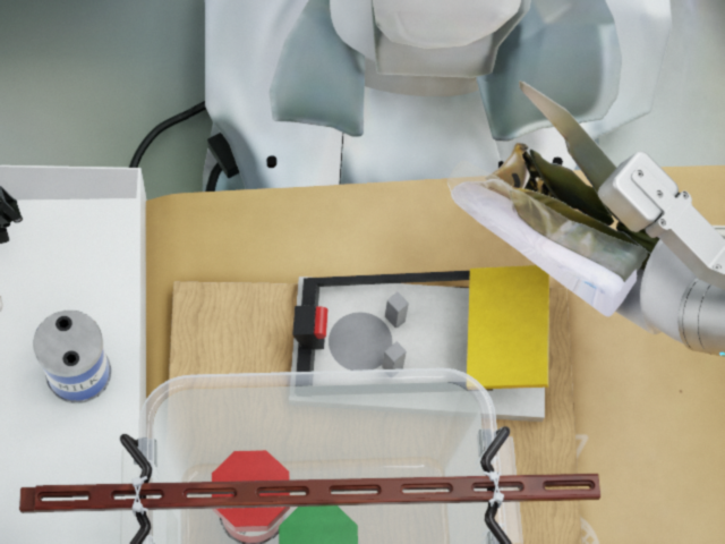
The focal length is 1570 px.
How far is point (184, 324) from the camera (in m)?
1.333
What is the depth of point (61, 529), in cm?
123.5
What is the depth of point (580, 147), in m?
1.254
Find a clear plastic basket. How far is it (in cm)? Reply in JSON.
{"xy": [390, 450], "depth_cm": 127.3}
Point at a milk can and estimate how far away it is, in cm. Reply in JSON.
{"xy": [73, 355], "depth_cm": 121.9}
